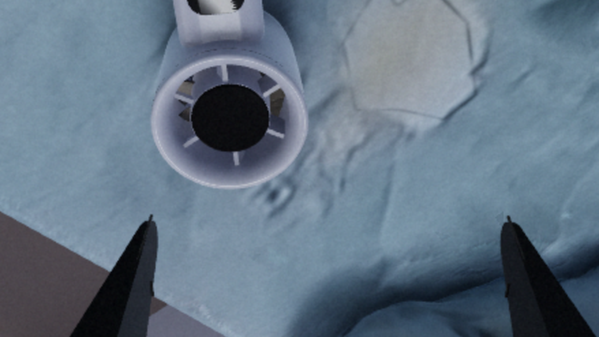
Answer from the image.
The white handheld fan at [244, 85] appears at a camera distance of 231 millimetres.
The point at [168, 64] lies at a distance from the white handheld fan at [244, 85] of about 28 millimetres.
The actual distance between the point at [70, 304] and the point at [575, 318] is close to 1697 millimetres.
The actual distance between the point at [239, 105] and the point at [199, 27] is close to 30 millimetres.
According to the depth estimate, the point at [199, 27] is 224 millimetres from the camera.
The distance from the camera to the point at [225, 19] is 223 millimetres.
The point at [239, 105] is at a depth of 233 millimetres.
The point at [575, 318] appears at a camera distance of 96 millimetres.
